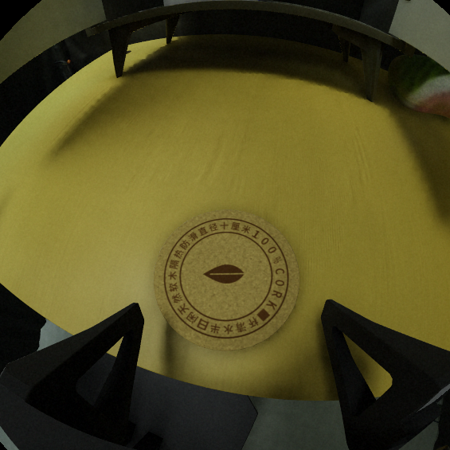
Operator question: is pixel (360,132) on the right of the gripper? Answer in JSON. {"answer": true}
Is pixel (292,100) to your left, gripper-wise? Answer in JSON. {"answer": false}
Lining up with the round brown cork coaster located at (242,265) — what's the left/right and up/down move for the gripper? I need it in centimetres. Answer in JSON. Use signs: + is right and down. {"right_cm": 0.7, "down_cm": -0.4}
